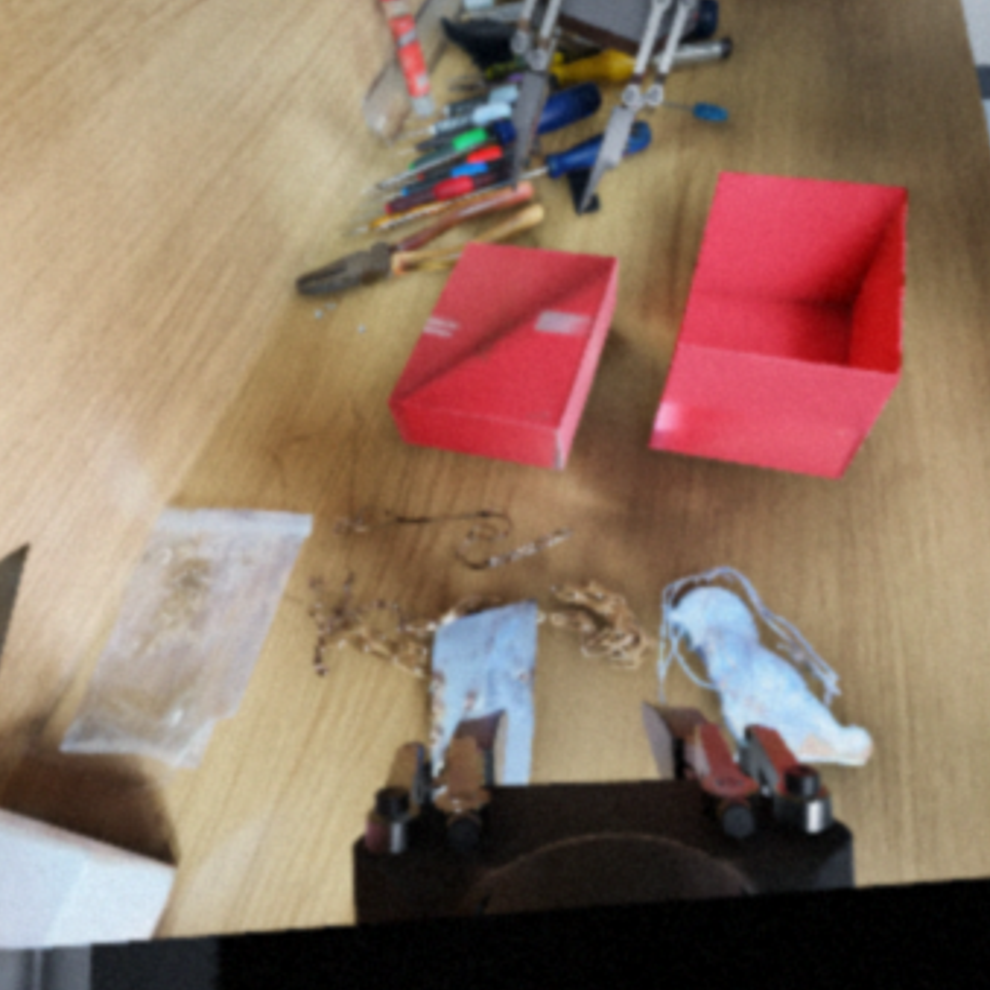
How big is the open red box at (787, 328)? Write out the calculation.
Physical size: about 15.0 cm
Endpoints: (765, 466), (813, 178)
Size in pixels = sqrt((813 - 765)^2 + (466 - 178)^2) = 292 px
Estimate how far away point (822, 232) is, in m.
0.351
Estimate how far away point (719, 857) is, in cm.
11.3
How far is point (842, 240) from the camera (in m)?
0.352
